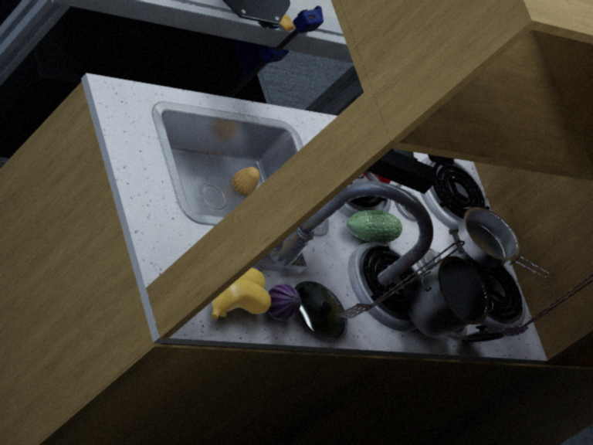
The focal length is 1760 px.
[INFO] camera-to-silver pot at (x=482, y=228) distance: 2.50 m
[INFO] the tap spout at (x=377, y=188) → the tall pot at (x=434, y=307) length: 0.24 m
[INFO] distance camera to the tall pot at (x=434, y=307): 2.26 m
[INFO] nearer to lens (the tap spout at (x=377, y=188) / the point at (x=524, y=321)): the tap spout at (x=377, y=188)
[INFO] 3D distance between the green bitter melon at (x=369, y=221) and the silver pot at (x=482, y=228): 0.25 m
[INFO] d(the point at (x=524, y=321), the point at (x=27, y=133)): 0.76 m
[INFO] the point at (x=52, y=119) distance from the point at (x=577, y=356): 1.00 m
